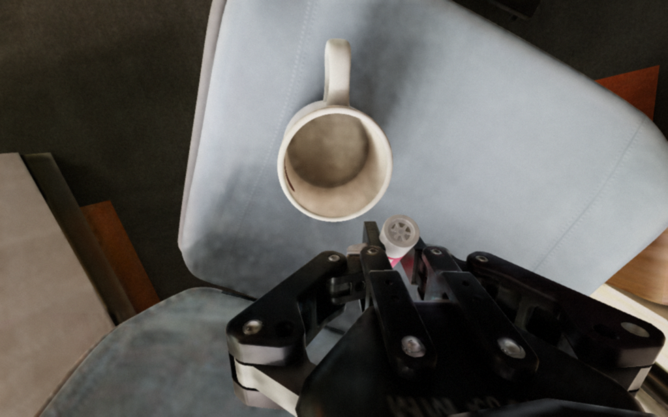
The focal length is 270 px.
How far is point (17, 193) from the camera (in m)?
0.791
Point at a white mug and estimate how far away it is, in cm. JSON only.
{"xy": [355, 162], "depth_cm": 30.1}
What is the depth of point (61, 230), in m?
0.884
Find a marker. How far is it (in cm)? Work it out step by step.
Pixel: (396, 229)
Edges: (383, 225), (409, 250)
Apparent size = √((409 − 383)² + (250 − 225)²) = 36 px
Real size ≈ 1.7 cm
Distance from the camera = focal length × real size / apparent size = 270 × 1.7 / 36 = 12.8 cm
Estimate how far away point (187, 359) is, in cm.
27.4
